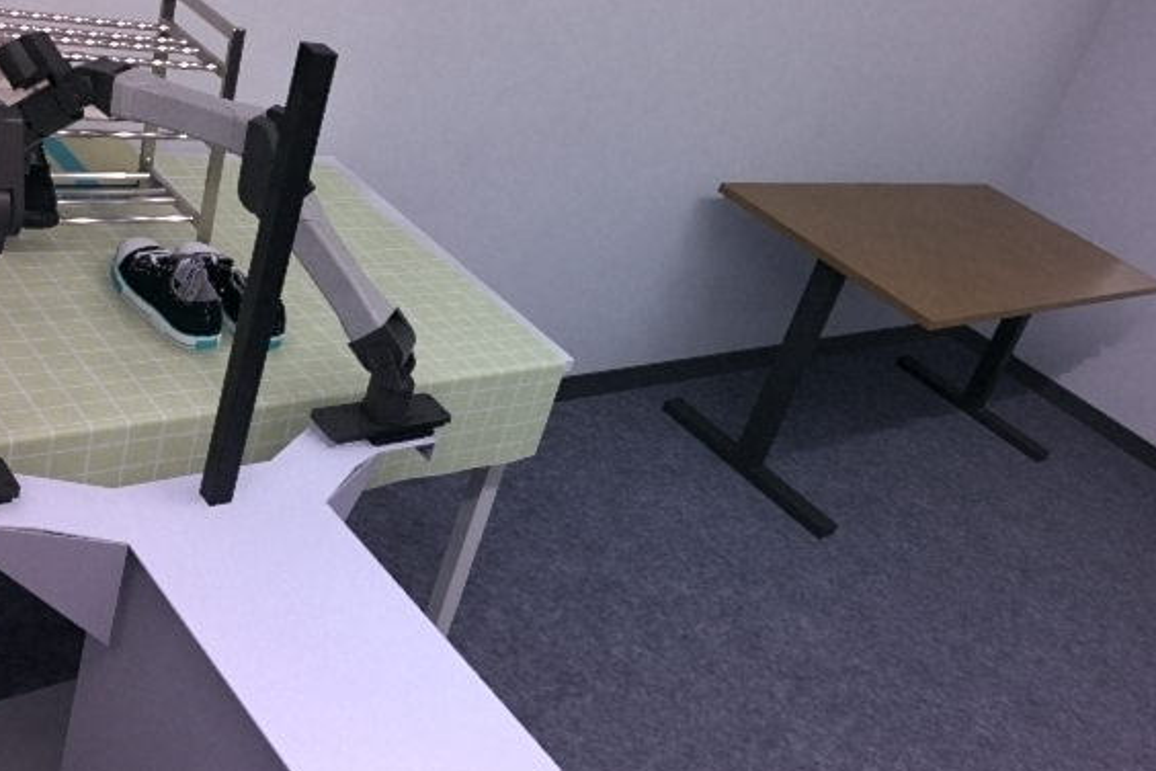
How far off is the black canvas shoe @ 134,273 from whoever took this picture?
1.85 meters.
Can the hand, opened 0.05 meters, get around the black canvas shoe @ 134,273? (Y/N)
N.
